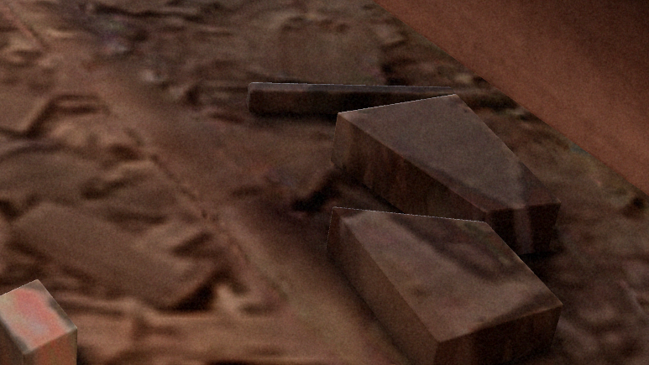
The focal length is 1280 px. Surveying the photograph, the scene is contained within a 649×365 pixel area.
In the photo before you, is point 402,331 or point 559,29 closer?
point 559,29

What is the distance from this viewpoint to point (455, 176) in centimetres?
26.0

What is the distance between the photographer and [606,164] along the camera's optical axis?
0.444 ft

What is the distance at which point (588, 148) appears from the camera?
0.137m

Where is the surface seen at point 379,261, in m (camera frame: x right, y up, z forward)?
(0.010, -0.014, 0.235)

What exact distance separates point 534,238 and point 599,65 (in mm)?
133

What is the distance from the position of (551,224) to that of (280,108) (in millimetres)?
72

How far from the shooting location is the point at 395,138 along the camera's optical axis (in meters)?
0.270

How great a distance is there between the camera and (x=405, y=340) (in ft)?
0.746

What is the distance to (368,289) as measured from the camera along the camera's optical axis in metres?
0.239

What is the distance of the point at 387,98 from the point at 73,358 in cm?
11.7

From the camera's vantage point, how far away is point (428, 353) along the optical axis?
0.723 ft

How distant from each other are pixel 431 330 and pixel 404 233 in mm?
29

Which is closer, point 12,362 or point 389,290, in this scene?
point 12,362

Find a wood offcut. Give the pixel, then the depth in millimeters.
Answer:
(426, 280), 232 millimeters

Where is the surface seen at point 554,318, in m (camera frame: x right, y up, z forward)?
(0.041, -0.024, 0.231)

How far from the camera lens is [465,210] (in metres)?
0.254

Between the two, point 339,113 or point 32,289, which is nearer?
point 32,289
